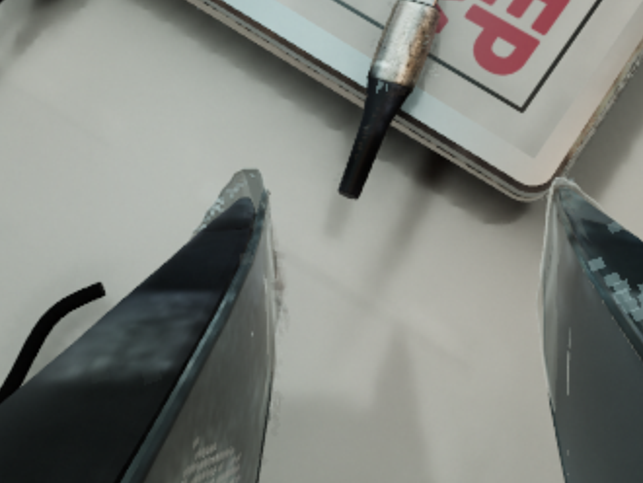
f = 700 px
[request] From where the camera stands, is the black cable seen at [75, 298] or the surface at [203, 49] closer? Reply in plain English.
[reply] the black cable seen at [75, 298]
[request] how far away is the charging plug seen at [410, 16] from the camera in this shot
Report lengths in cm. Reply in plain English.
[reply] It's 14.0 cm away.
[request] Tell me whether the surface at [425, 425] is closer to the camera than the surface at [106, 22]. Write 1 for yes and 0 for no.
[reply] 1
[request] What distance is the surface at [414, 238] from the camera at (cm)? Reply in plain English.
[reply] That's 15.9 cm.
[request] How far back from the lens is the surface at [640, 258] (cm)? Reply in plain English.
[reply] Approximately 6.2 cm.
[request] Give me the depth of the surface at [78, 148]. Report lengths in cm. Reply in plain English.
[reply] That's 17.8 cm.
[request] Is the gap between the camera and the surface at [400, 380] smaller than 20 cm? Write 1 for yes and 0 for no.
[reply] 1
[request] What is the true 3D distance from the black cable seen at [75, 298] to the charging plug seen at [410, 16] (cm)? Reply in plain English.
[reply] About 9.2 cm.
